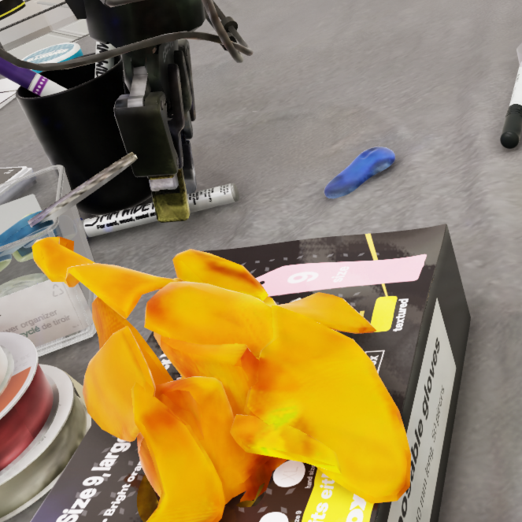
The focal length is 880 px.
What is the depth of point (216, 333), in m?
0.322
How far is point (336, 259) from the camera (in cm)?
41.5
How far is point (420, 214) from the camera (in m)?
0.542
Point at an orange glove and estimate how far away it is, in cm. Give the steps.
Pixel: (216, 431)
Endpoints: (86, 408), (372, 325)
Span in the image = √((372 - 86)² + (408 - 325)²) = 298 px
Real span ≈ 10.9 cm
Depth = focal length × real span / span in the image = 880 × 10.9 / 298 = 32.2 cm
